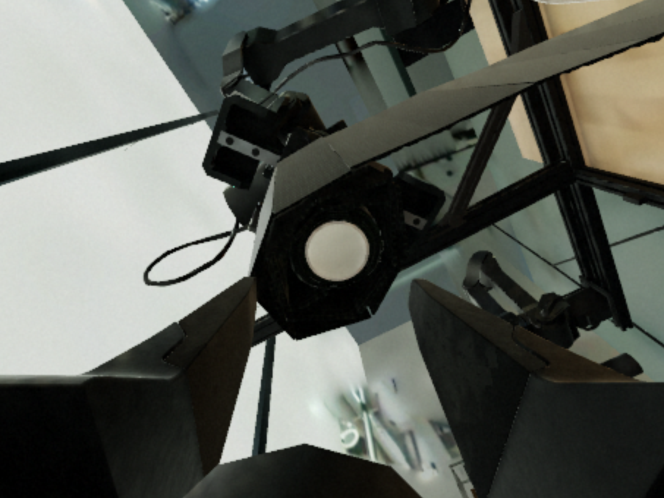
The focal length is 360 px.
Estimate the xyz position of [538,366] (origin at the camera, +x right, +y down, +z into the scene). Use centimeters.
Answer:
(3.5, 2.0, 6.4)

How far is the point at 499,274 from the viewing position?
882 millimetres

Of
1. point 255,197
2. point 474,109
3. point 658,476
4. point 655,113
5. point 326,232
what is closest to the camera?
point 658,476

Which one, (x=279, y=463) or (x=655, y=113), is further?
(x=655, y=113)

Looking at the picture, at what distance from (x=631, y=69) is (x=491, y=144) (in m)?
0.17

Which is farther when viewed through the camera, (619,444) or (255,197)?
(255,197)

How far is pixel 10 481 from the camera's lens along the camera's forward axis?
0.04 m

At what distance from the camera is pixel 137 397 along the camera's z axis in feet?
0.14

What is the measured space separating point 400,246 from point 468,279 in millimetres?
842

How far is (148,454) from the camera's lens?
47mm

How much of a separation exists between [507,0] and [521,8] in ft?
0.18

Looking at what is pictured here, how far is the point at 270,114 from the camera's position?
0.25 m

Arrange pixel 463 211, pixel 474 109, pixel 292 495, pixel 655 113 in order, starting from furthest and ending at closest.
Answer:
pixel 463 211
pixel 655 113
pixel 474 109
pixel 292 495

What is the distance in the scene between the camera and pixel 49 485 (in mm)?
38

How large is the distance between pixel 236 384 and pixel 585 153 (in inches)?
25.28

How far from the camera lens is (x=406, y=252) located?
13.0cm

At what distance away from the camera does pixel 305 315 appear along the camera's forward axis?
0.436 ft

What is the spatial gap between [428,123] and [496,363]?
3.33 inches

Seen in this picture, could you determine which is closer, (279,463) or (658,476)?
(279,463)

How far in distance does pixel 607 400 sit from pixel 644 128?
53.1 centimetres

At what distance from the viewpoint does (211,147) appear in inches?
9.95

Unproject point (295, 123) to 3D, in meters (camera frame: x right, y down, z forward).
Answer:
(-0.043, -0.137, 0.382)

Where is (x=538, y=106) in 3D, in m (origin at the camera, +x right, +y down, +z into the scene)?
(0.322, -0.228, 0.589)
